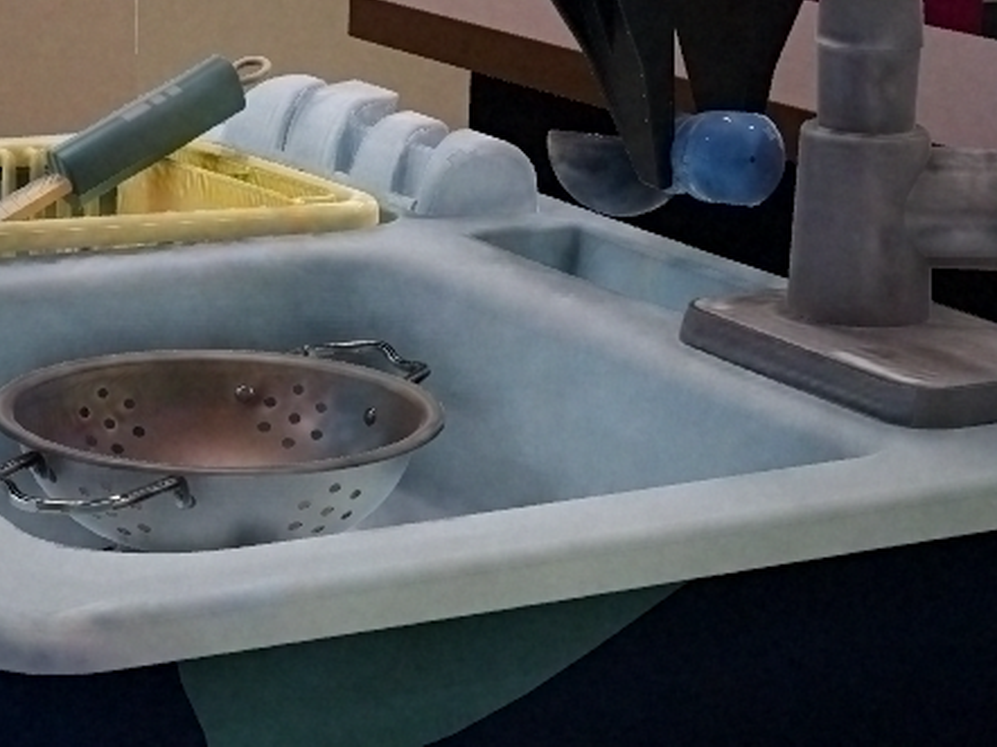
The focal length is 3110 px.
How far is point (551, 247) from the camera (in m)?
0.797
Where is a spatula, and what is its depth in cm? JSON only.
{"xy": [100, 150], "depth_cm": 83.8}
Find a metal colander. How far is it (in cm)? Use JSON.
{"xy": [183, 405], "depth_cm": 73.3}
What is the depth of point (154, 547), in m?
0.665
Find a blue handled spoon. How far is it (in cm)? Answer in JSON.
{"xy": [607, 172], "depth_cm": 74.0}
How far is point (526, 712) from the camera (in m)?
0.564
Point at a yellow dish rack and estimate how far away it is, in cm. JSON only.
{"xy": [204, 172], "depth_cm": 82.8}
